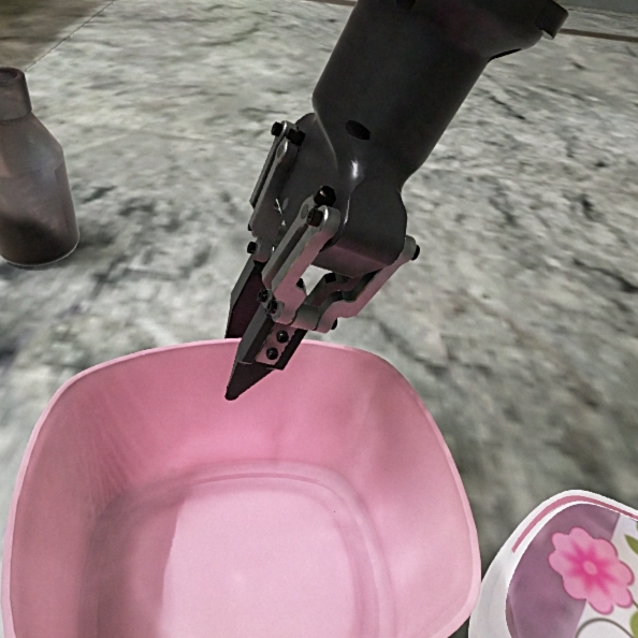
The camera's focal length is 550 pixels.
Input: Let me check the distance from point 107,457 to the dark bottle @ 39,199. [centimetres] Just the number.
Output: 22.0
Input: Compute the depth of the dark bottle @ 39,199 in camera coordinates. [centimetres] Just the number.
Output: 39.4
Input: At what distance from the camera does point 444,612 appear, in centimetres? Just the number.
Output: 21.7
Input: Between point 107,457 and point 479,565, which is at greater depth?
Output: point 107,457
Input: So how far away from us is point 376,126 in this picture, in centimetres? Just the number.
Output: 17.8
